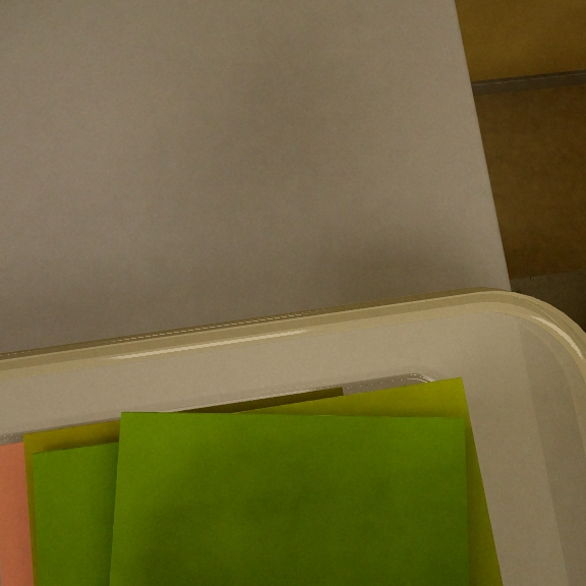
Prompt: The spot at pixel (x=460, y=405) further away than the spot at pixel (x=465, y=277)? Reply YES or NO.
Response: NO

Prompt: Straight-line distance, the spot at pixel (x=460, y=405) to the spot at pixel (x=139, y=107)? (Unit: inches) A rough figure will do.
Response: Roughly 5 inches.

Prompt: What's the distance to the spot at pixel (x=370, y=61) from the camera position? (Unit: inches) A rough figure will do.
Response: The camera is 7 inches from the spot at pixel (x=370, y=61).

